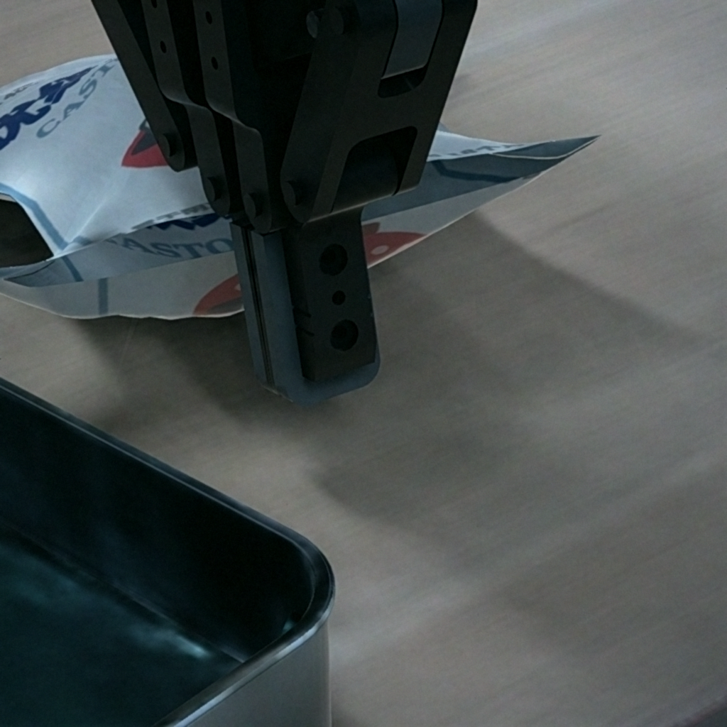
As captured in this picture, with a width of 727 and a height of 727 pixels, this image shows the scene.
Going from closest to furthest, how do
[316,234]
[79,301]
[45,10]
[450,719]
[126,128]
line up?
[450,719] → [316,234] → [79,301] → [126,128] → [45,10]

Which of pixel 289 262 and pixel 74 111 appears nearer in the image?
pixel 289 262

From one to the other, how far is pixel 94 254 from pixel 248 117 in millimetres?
107

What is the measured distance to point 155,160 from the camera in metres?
0.60

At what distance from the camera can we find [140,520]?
51.5cm

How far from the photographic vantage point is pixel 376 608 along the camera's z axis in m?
0.53

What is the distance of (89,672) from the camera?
1.668 ft

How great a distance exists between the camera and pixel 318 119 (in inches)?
19.77

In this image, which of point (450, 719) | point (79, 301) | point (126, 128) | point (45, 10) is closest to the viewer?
point (450, 719)

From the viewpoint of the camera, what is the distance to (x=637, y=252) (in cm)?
64.2

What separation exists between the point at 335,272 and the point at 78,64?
20.0 cm

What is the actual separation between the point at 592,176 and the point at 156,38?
165mm

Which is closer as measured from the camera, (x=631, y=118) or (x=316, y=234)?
(x=316, y=234)

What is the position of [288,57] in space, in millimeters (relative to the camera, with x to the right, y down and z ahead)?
(-14, -58, 520)

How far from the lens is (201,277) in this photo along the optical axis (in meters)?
0.59

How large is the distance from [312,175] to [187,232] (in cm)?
14.0

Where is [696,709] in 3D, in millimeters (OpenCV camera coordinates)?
(60, 63, 502)

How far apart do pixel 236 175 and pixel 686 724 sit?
0.14m

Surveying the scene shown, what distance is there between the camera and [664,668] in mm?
512

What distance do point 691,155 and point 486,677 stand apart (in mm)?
211

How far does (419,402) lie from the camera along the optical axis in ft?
1.94

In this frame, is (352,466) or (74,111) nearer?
(352,466)

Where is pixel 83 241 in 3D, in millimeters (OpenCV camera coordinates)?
(-58, -25, 575)
